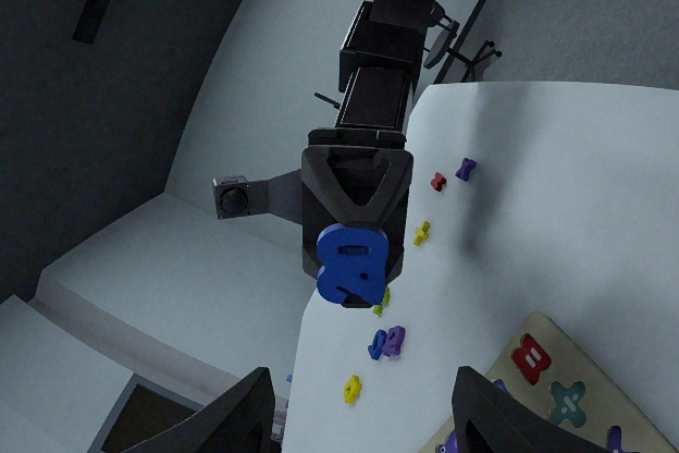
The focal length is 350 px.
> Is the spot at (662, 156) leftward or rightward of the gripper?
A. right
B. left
A
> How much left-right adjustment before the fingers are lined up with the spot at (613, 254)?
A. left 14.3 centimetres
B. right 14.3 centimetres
B
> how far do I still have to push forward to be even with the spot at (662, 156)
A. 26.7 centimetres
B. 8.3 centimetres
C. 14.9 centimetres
B
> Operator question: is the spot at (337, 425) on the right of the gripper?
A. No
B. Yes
A
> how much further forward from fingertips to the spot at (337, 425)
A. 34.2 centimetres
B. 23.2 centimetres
B
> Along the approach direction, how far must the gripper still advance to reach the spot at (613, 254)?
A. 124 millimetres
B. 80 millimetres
B
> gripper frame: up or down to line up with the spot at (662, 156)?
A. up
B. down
A
